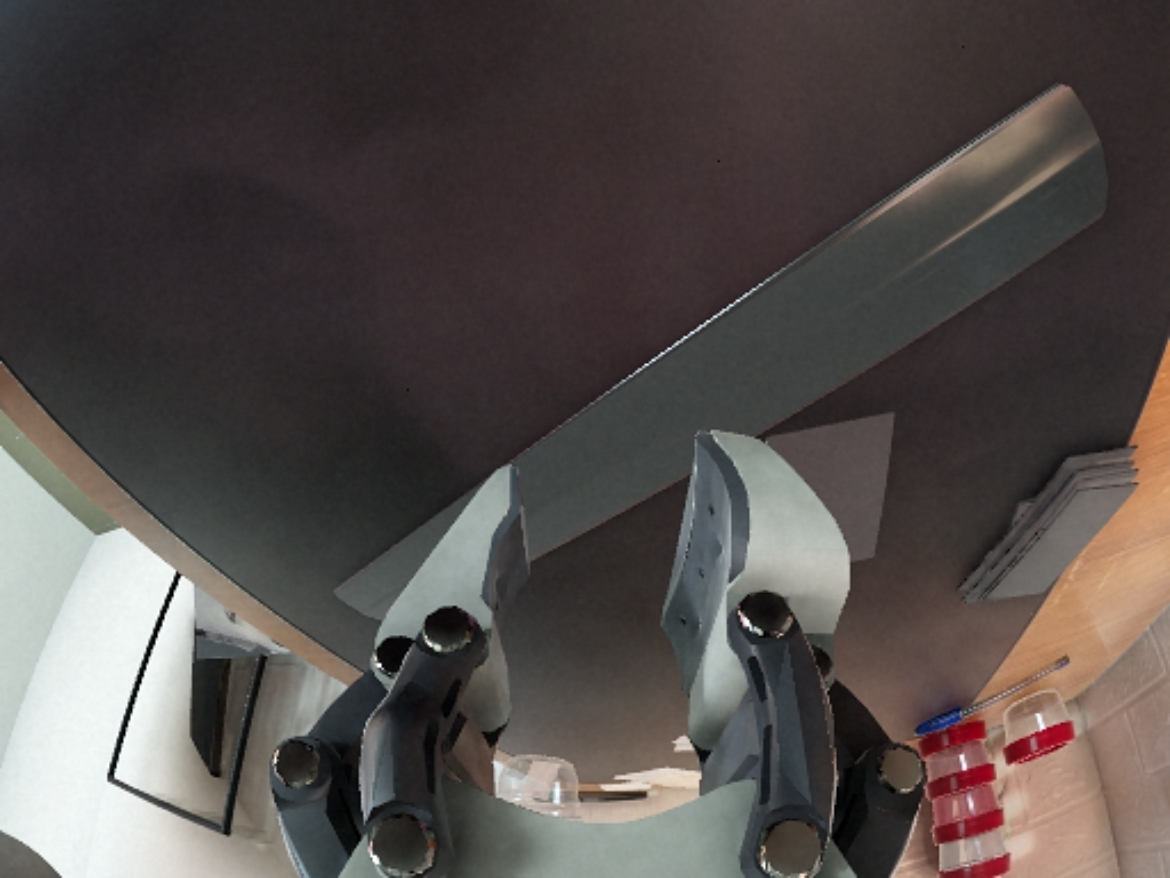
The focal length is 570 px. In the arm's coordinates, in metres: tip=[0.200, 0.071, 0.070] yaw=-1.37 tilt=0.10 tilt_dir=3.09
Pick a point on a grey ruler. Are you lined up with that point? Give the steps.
Grey ruler: at (940, 229)
Spot straight below the gripper: (601, 406)
Offset right in the image ≈ 0.075 m
Offset up in the image ≈ 0.055 m
Image right, in the arm's axes = (cos(yaw), sin(yaw)) = (cos(-1.37), sin(-1.37)) = (0.199, -0.980)
Image up, in the arm's axes = (-sin(yaw), cos(yaw)) = (0.980, 0.199)
Move = offset right × image right + offset up × image up = 0.075 × (0.199, -0.980) + 0.055 × (0.980, 0.199) = (0.069, -0.063) m
Goal = tip + move = (0.200, 0.071) + (0.069, -0.063) = (0.269, 0.008) m
Length of the move = √(0.069² + (-0.063)²) = 0.093 m
Lined up (within 0.02 m)? 0.093 ≥ 0.02, so no
